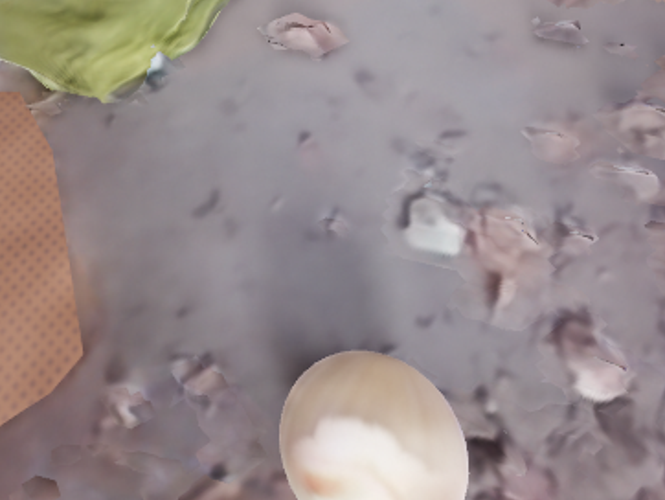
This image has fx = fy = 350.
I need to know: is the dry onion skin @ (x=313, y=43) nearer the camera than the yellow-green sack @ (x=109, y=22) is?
No.
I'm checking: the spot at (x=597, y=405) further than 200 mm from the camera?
Yes.
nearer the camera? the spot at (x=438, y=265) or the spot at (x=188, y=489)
The spot at (x=188, y=489).
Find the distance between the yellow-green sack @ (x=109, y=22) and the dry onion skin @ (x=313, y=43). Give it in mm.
164 mm.
